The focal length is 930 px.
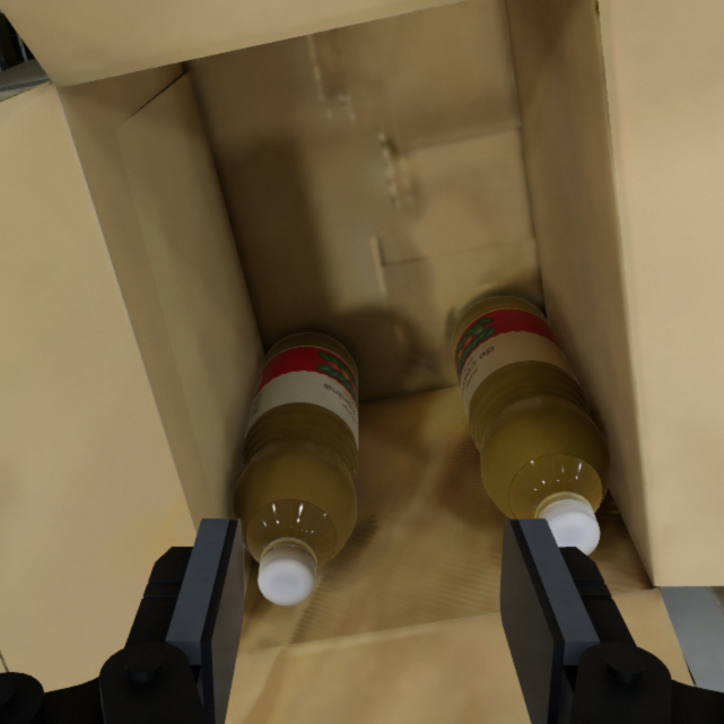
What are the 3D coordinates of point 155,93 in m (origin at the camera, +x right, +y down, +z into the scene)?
(-0.128, -0.166, 0.561)

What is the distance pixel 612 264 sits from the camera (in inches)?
17.63

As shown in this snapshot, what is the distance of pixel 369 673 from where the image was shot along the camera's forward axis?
500mm

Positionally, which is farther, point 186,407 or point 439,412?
point 439,412

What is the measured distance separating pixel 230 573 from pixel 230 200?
1.850ft

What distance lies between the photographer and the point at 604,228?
449 millimetres

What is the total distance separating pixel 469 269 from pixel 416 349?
78mm

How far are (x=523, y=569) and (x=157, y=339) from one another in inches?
13.88

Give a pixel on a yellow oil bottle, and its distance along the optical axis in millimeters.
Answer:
(516, 437), 537 millimeters

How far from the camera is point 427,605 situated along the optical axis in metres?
0.53

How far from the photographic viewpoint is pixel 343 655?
511mm

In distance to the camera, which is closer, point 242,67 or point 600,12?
point 600,12

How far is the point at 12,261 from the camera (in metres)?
0.38

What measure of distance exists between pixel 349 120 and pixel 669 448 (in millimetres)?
338

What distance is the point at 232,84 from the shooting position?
2.151 ft

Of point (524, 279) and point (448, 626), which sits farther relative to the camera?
point (524, 279)

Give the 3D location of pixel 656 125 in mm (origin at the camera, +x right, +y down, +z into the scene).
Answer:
(127, -102, 397)

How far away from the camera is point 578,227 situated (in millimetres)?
518
